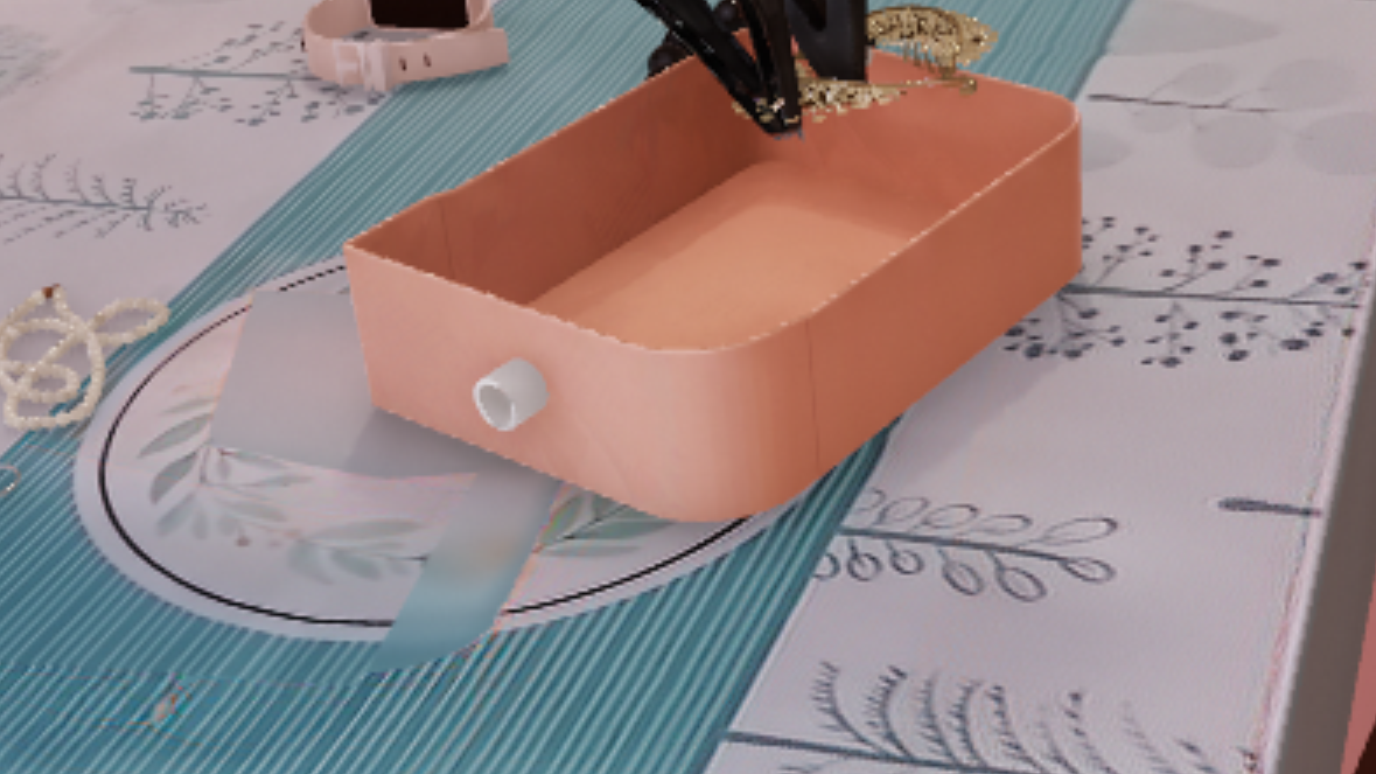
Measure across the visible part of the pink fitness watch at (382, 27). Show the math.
Physical size ≈ 7.0 cm
Opposite edges: (301, 45), (490, 5)
Size in pixels = √((490 − 301)² + (45 − 5)²) = 193 px
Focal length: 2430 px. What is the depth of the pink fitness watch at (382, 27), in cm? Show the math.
Distance from the camera = focal length × physical size ÷ size in pixels = 2430 × 7.0 ÷ 193 = 88.1 cm
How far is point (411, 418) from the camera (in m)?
0.682
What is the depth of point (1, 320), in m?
0.742
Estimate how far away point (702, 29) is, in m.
0.686
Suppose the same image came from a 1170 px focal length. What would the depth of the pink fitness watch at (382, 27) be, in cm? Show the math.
Distance from the camera = focal length × physical size ÷ size in pixels = 1170 × 7.0 ÷ 193 = 42.4 cm
